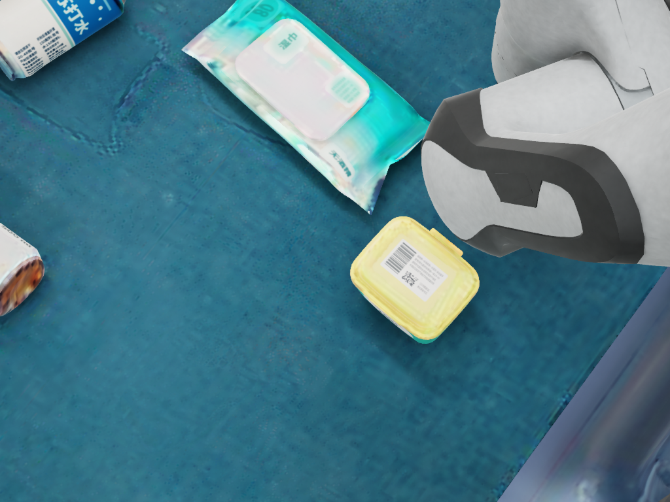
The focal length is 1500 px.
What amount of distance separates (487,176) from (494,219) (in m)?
0.03

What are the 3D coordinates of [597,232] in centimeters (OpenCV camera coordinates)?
(12.5, -0.9, 71.4)

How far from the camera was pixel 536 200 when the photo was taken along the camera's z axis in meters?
0.76

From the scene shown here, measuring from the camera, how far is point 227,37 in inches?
50.23

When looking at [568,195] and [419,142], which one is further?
[419,142]

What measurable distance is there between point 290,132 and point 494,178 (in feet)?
1.51

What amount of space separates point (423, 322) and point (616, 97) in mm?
353

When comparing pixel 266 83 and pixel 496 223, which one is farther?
pixel 266 83

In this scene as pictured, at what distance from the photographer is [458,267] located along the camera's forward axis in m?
1.18

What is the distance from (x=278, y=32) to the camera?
4.135 feet

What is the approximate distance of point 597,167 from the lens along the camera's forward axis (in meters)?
0.70

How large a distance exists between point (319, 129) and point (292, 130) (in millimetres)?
26

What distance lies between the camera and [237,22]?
1.29 meters

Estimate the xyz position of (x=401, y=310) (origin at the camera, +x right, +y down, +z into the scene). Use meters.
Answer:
(0.052, 0.046, 1.169)

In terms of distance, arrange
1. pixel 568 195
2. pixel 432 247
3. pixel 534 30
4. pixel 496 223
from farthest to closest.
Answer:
pixel 432 247 > pixel 534 30 > pixel 496 223 > pixel 568 195

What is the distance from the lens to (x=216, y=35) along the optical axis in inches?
50.82

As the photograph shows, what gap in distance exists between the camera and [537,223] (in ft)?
2.55

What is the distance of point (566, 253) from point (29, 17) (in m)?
0.65

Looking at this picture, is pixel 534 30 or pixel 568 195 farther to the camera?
pixel 534 30

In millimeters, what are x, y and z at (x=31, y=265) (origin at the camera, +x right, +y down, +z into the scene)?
(-247, 11, 1214)

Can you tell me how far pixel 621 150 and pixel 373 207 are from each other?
56.0 centimetres

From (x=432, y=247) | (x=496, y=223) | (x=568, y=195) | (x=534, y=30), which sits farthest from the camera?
(x=432, y=247)

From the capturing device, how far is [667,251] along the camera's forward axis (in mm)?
697
